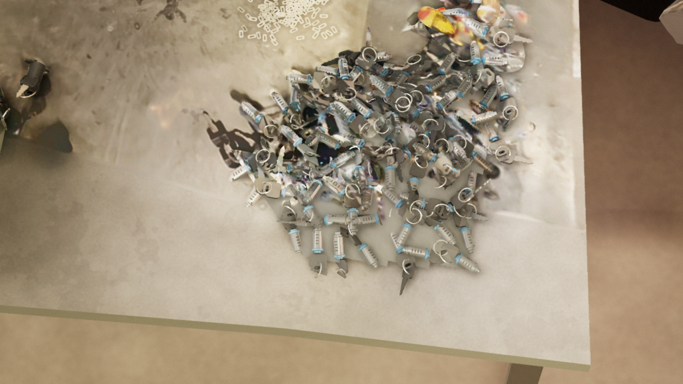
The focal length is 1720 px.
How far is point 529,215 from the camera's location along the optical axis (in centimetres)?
236.1

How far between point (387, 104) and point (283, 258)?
0.265 metres

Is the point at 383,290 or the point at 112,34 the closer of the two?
the point at 383,290

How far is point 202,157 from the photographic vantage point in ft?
7.880

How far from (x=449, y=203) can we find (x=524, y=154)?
0.135 metres

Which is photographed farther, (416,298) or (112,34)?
(112,34)

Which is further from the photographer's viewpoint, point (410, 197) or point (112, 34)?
point (112, 34)

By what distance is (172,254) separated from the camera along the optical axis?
234.4 cm

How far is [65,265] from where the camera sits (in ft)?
7.675

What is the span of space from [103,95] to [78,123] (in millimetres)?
55

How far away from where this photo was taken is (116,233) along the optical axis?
92.80 inches

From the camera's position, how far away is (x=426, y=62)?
2.453m

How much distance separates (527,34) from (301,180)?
39.9 centimetres

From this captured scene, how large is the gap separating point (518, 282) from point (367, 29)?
1.380 feet

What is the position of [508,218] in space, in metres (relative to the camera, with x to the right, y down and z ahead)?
(0.230, 0.036, 2.360)

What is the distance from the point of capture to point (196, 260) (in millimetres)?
2340

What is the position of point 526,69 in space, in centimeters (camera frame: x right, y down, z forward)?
(26.4, -17.5, 245.1)

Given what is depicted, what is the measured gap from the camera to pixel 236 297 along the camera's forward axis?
2318 millimetres

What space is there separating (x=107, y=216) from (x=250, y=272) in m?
0.215

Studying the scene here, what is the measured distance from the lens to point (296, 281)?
2326 millimetres

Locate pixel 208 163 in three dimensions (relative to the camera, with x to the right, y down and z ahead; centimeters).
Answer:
(-18.6, -4.0, 239.8)
